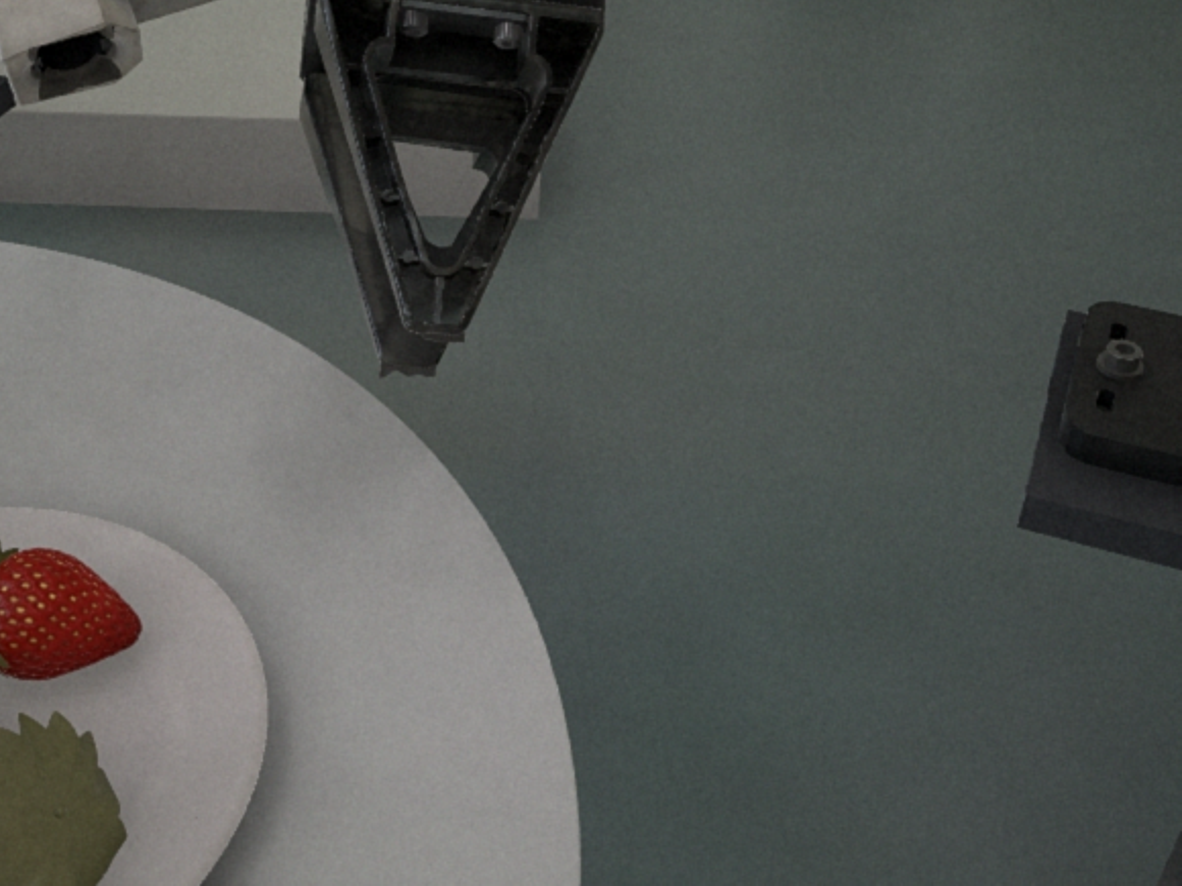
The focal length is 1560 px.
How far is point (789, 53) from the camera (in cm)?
221.4
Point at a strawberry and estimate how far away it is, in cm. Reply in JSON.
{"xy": [33, 622], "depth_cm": 36.8}
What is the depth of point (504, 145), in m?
0.392
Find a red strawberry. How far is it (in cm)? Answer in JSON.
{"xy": [43, 799], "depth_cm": 32.4}
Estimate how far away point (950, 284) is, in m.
1.765
